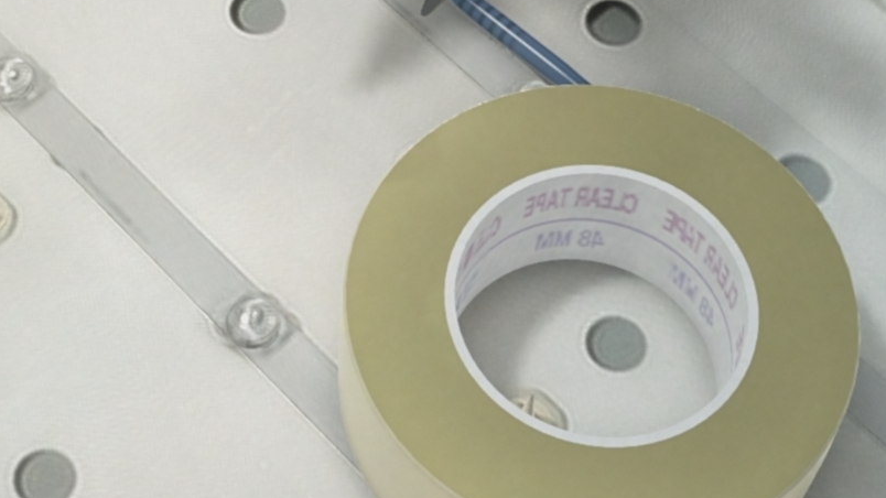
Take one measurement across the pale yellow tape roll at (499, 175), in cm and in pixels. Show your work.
Real size ≈ 13.4 cm
Opposite edges: (340, 311), (858, 311)
Size in the image = 858 − 340 = 518 px
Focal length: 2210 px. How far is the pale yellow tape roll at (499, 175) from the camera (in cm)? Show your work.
Distance from the camera = focal length × real size ÷ size in the image = 2210 × 13.4 ÷ 518 = 57.2 cm
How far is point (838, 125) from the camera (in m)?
0.66
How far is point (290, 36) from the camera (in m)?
0.67
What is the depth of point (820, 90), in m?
0.66
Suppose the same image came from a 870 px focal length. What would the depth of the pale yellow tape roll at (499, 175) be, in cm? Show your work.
Distance from the camera = focal length × real size ÷ size in the image = 870 × 13.4 ÷ 518 = 22.5 cm
